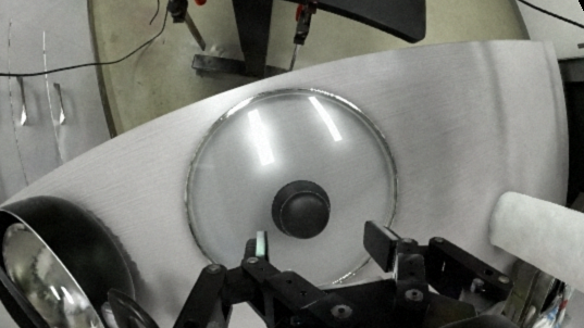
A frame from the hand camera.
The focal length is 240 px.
1. What's the planar correction from the current tool axis to the paper towel roll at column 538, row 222, in cm? Use a full sentence.
The offset is 36.4 cm to the right and 3.4 cm down.
2. What's the planar correction from the current tool axis to the spot at column 227, row 111, in cm? Use a full sentence.
The offset is 7.2 cm to the left and 9.2 cm up.
3. What's the planar correction from the current tool axis to the spot at column 185, row 289, in cm? Use a full sentence.
The offset is 13.9 cm to the left and 12.6 cm down.
